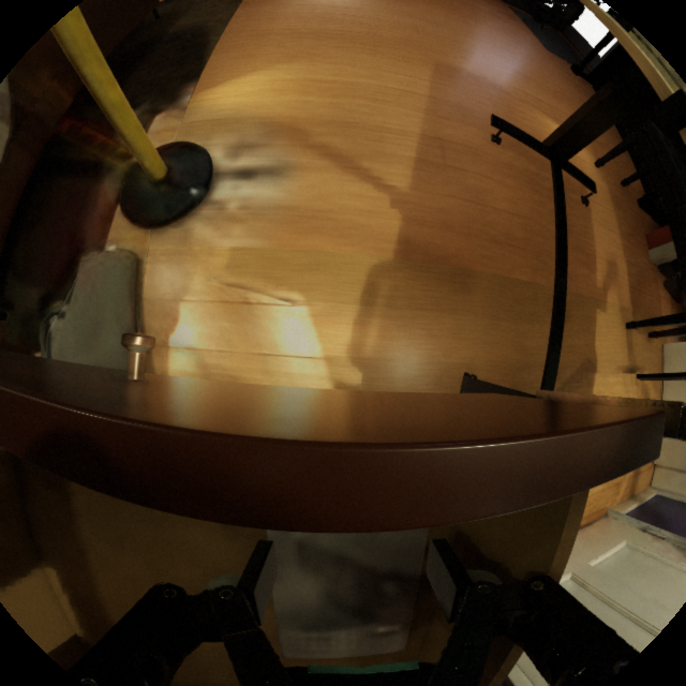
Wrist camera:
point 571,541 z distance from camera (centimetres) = 6.6
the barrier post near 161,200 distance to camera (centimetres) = 71.4
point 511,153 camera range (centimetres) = 93.5
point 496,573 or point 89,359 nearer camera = point 496,573
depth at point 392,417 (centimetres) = 6.6
